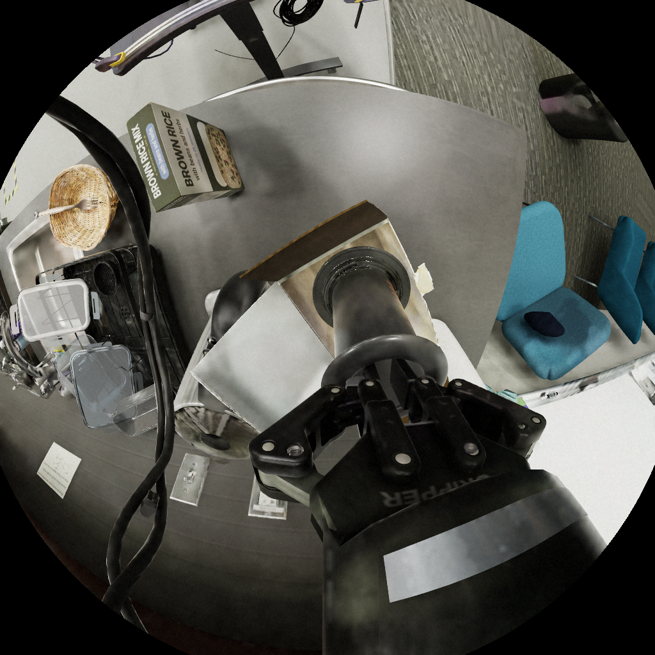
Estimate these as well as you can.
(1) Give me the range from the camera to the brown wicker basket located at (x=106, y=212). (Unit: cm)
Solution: 28.6 cm
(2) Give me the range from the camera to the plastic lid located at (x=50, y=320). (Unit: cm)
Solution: 25.8 cm
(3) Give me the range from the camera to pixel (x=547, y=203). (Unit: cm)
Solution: 62.3 cm
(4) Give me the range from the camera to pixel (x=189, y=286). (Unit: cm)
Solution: 38.3 cm
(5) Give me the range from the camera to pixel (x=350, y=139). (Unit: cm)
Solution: 26.7 cm
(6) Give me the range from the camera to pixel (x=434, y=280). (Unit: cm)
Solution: 38.1 cm
